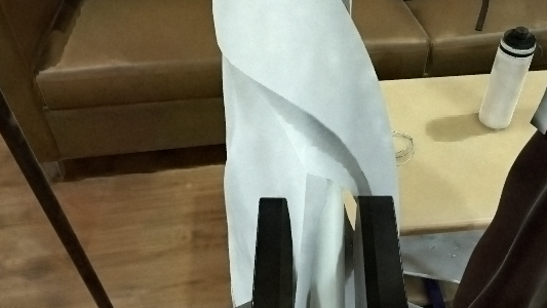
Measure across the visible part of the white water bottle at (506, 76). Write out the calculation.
True span ≈ 25.2 cm
Edges: (484, 124), (528, 32)
Apparent span = sqrt((528 - 484)^2 + (124 - 32)^2) = 102 px
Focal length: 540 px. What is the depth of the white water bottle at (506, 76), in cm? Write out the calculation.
Depth = focal length * true span / apparent span = 540 * 25.2 / 102 = 133.4 cm
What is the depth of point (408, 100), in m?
1.424
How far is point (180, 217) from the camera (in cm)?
170.2
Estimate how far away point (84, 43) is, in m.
1.617
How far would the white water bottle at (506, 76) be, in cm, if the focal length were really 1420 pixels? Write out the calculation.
Depth = focal length * true span / apparent span = 1420 * 25.2 / 102 = 350.8 cm
